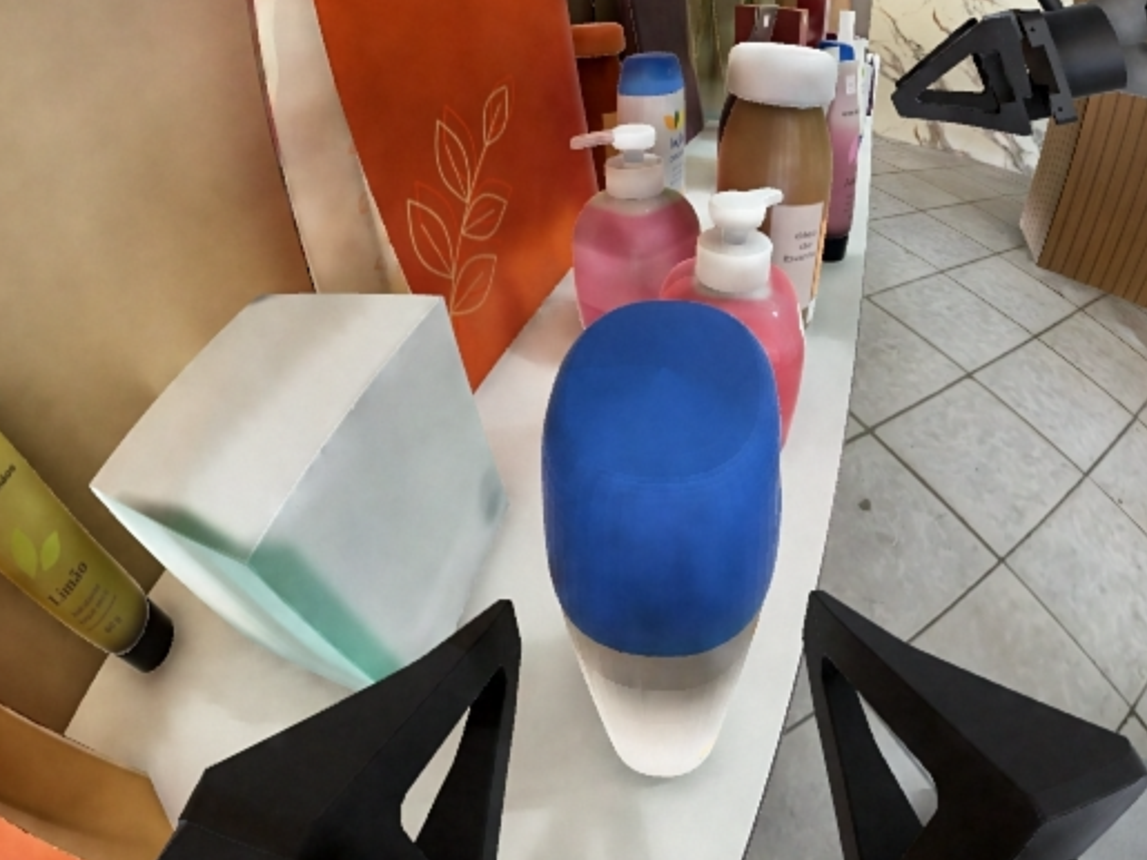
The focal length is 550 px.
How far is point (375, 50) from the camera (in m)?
0.162
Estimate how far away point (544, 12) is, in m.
0.265
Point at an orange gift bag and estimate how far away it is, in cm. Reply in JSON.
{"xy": [457, 25], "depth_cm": 20.2}
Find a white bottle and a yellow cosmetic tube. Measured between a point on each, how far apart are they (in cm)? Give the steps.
White bottle: at (671, 531), depth ~ 6.2 cm
Yellow cosmetic tube: at (72, 578), depth ~ 12.2 cm
Difference across the image ~ 22.9 cm
Depth difference = 12.2 - 6.2 = 6.0 cm
Total distance = sqrt(difference across the image**2 + depth difference**2) = sqrt(22.9**2 + 6.0**2) = 23.7 cm
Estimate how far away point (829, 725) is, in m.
0.096
